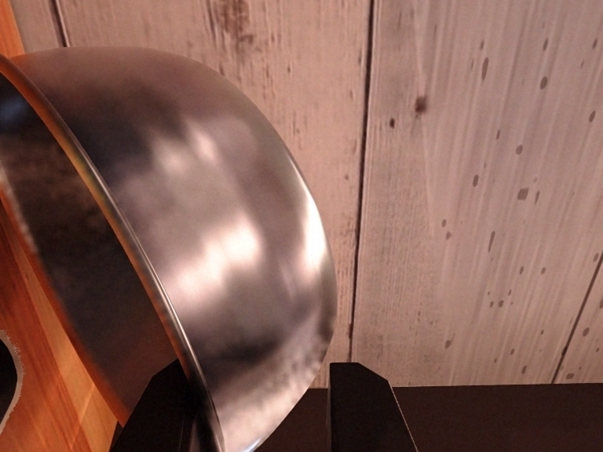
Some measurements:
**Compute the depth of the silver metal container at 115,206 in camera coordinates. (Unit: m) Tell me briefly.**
Estimated at 0.088 m.

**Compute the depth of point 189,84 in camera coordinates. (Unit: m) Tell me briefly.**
Estimated at 0.114 m.

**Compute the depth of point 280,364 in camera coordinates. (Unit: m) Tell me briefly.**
Estimated at 0.112 m.

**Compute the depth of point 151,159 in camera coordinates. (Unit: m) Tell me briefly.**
Estimated at 0.098 m.

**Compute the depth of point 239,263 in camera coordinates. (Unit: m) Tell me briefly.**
Estimated at 0.102 m.

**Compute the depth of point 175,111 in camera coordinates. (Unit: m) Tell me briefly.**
Estimated at 0.106 m.

